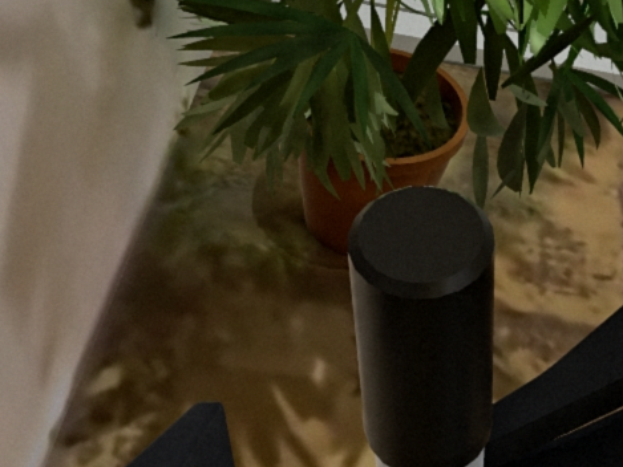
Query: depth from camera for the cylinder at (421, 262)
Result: 10.2 centimeters
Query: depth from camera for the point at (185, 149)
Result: 130.6 centimeters
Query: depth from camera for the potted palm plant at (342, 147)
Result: 77.6 centimeters
